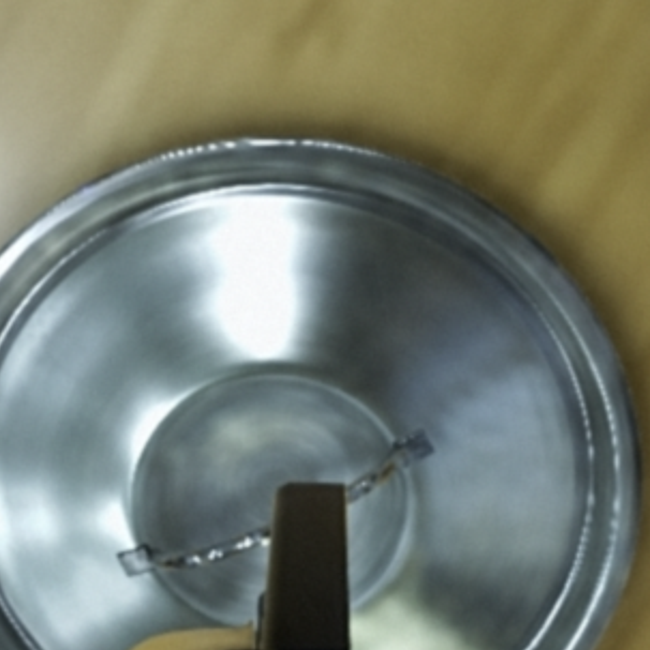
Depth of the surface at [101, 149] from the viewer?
26.5 centimeters.
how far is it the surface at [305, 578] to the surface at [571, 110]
13.8 centimeters.
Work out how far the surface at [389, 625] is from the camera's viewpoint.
28.1 centimeters.
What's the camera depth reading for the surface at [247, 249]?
26.5 centimeters.
